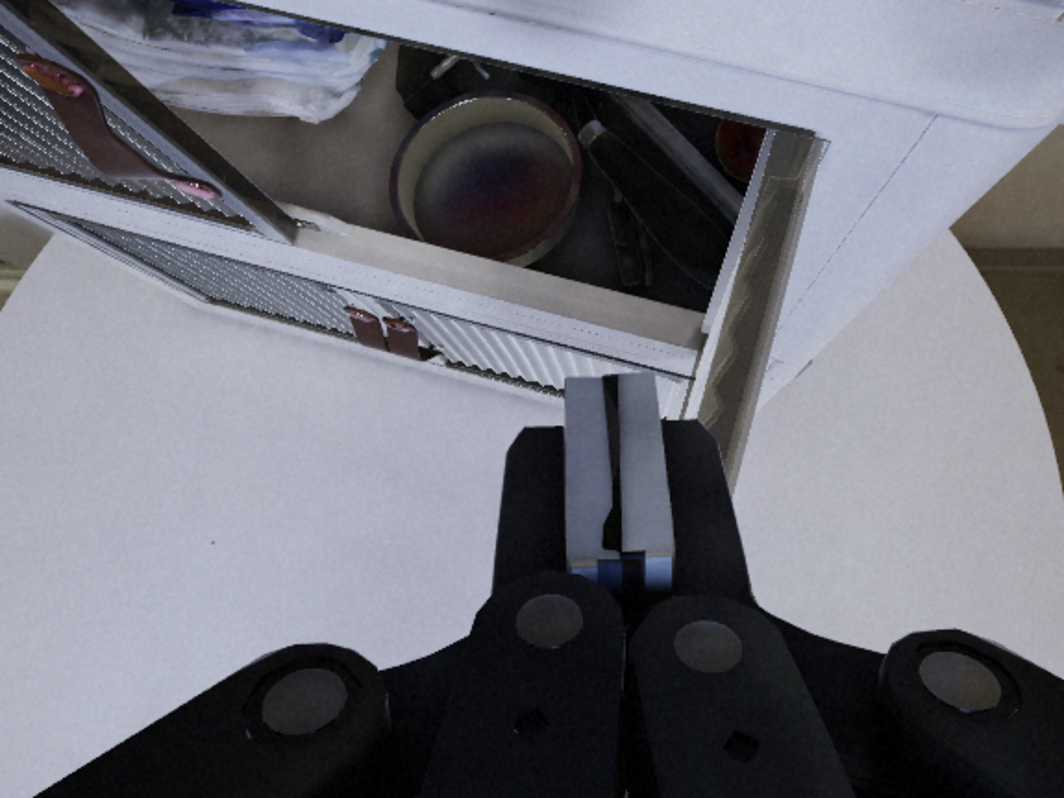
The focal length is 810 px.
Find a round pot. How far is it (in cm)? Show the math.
Location: (445, 165)
Edge pixels: (398, 149), (579, 194)
Apparent span = sqrt((579 - 398)^2 + (194 - 149)^2) = 187 px
Actual span: about 9.3 cm
Depth = focal length * actual span / apparent span = 810 * 9.3 / 187 = 40.3 cm
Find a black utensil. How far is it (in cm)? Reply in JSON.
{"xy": [655, 204], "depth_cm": 37.2}
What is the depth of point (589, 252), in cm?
40.3
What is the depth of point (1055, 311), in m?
1.409
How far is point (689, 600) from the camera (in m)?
0.067
